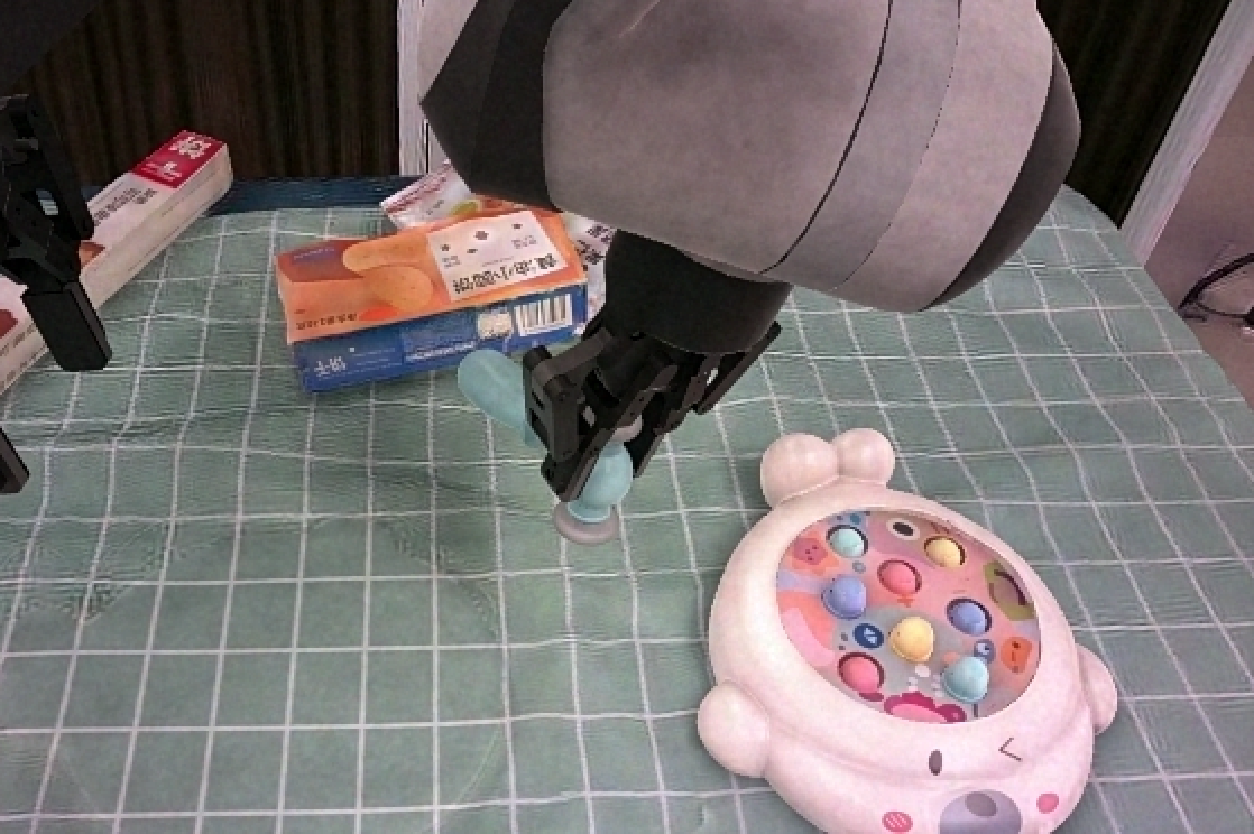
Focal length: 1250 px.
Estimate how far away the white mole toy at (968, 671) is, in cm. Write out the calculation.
True size ≈ 22.0 cm
Edge pixels: (717, 585), (1112, 721)
Size in pixels = √((1112 − 717)² + (721 − 585)²) = 418 px
Distance = focal length × true size / size in pixels = 1250 × 22.0 / 418 = 65.8 cm
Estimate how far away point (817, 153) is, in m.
0.317
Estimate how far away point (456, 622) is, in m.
0.708
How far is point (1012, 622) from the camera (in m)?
0.673
